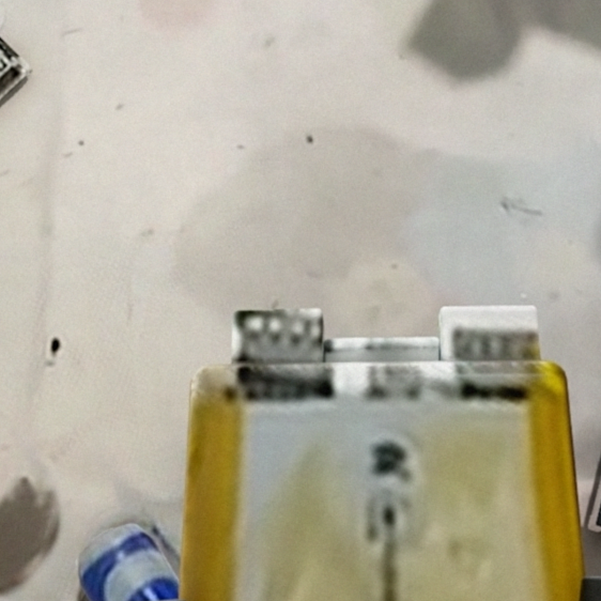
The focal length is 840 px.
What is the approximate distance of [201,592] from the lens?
0.357 feet

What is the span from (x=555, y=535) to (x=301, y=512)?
33 millimetres

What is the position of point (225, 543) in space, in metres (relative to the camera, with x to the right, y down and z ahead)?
(-0.010, 0.031, 0.110)

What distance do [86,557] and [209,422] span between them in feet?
0.355

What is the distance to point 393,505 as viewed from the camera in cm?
11.0

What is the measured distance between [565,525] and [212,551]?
46 mm

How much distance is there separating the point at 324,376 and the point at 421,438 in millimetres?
16

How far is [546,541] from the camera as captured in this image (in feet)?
0.352

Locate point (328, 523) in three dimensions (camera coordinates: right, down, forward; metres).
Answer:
(0.004, 0.029, 0.110)

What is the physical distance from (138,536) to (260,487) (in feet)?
0.357

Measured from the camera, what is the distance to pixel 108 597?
0.658ft

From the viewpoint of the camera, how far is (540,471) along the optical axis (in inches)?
4.32

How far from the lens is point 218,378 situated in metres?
0.117

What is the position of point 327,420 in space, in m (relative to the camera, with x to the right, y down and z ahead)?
(0.004, 0.016, 0.114)

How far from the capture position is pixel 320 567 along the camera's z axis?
0.356 ft

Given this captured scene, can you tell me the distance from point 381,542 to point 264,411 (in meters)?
0.023

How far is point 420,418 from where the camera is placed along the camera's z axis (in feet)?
0.371

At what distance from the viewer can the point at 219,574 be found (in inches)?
4.30
